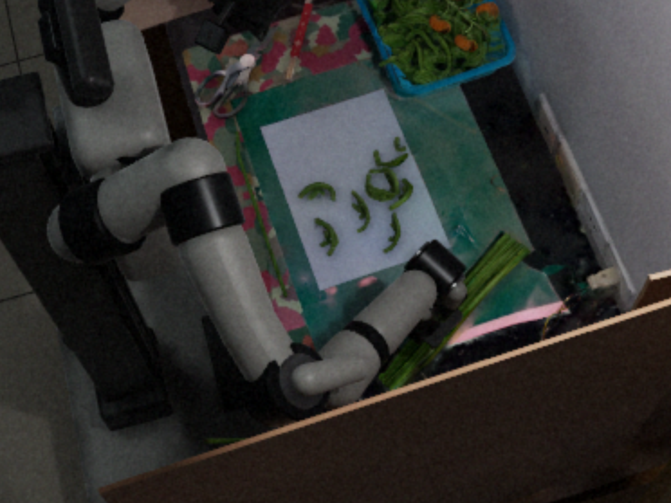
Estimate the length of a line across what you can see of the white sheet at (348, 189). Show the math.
True size ≈ 21.2 cm
Opposite edges: (290, 211), (416, 165)
Size in the image = sqrt((416 - 290)^2 + (211 - 165)^2) = 134 px
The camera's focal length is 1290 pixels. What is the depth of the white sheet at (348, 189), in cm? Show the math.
Distance = focal length * true size / size in the image = 1290 * 21.2 / 134 = 204.1 cm
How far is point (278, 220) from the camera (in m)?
2.01
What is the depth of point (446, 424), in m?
1.27
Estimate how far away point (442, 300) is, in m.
1.65
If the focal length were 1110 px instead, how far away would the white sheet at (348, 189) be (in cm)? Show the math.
Distance = focal length * true size / size in the image = 1110 * 21.2 / 134 = 175.6 cm
